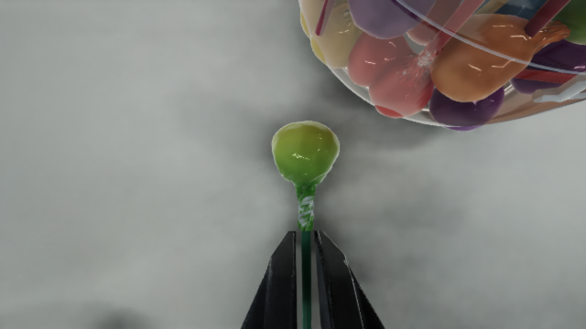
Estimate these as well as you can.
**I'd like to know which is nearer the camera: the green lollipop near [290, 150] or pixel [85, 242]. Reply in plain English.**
The green lollipop near [290, 150] is closer.

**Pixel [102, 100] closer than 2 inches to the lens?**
no

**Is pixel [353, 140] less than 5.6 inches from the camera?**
yes

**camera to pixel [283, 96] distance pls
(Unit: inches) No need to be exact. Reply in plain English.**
Looks like 4 inches.

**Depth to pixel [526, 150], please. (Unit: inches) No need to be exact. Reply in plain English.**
Depth: 4 inches.

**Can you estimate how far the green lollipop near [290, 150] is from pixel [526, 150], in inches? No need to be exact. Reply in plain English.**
My estimate is 5 inches.

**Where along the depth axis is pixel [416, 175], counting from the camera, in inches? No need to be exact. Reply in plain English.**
About 4 inches.

